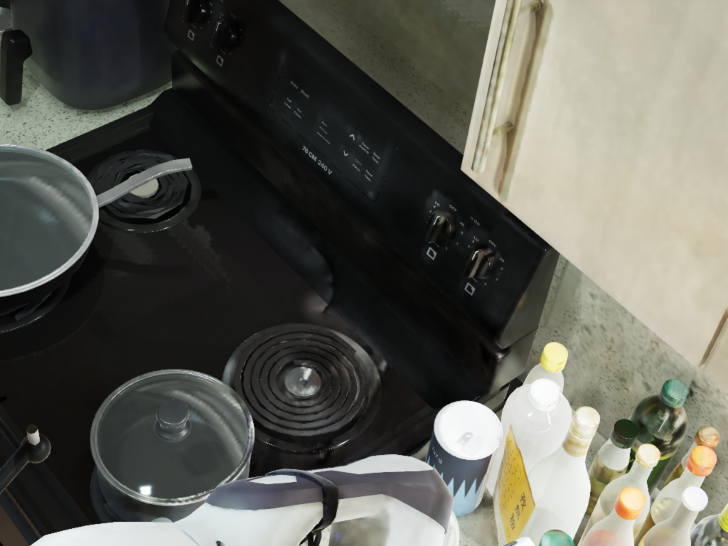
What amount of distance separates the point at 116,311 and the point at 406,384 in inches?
16.49

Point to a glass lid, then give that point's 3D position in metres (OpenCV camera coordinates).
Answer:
[175, 411], at (-0.221, 0.163, 1.433)

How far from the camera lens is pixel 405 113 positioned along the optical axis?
5.301 ft

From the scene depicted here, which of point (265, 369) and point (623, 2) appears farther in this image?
point (265, 369)

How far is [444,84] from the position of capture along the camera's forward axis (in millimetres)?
1642

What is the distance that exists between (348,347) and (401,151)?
292 mm

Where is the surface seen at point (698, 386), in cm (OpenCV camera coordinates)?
(41.3, 14.0, 150.7)

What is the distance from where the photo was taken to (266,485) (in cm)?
89.4

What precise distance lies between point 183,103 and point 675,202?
1.161 meters

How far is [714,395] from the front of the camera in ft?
4.891

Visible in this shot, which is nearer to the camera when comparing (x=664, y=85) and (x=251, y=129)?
(x=664, y=85)

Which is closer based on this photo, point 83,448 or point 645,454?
point 645,454

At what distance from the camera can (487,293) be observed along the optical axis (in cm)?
155.1

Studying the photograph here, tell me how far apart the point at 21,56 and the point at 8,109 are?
0.114 m

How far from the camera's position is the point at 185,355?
167.7 cm

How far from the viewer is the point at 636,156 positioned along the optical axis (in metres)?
0.991

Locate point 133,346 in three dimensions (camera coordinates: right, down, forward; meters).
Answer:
(-0.317, 0.101, 1.678)

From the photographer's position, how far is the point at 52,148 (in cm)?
190.5
